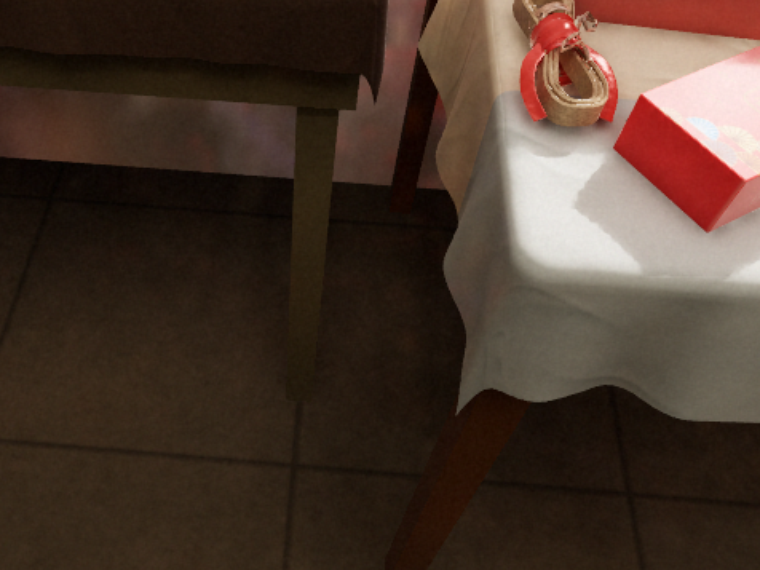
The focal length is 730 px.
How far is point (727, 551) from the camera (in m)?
1.05
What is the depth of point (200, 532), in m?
1.05
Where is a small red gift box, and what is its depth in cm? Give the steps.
Pixel: (714, 139)
Edges: (696, 71), (751, 210)
Apparent size = sqrt((751 - 696)**2 + (210 - 71)**2) = 149 px
Real size ~ 8.6 cm
Distance from the camera = focal length * real size / apparent size = 730 * 8.6 / 149 = 42.1 cm
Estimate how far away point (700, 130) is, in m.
0.39
